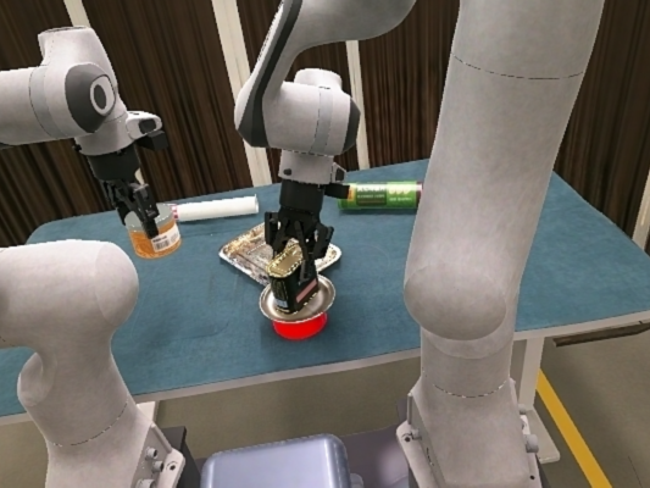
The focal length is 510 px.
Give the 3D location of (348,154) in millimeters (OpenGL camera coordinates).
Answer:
(87, 339, -1932)

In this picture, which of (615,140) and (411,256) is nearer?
(411,256)

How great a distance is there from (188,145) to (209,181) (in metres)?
0.134

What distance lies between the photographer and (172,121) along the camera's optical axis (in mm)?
1629

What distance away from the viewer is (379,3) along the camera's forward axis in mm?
536

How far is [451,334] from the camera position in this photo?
18.53 inches

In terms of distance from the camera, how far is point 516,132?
41.6cm

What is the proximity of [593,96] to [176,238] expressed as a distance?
4.190 feet

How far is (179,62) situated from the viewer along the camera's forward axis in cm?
150.0

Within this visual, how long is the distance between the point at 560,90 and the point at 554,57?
3.0 cm

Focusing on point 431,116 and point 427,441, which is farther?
point 431,116

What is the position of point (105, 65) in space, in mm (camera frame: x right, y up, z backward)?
(-320, 260, -743)

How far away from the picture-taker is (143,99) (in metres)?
1.620

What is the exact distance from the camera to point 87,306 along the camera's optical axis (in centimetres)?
51.7

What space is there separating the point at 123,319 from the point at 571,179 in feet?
5.013

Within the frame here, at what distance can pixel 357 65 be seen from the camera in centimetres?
176.7

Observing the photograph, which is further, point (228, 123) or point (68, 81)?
point (228, 123)
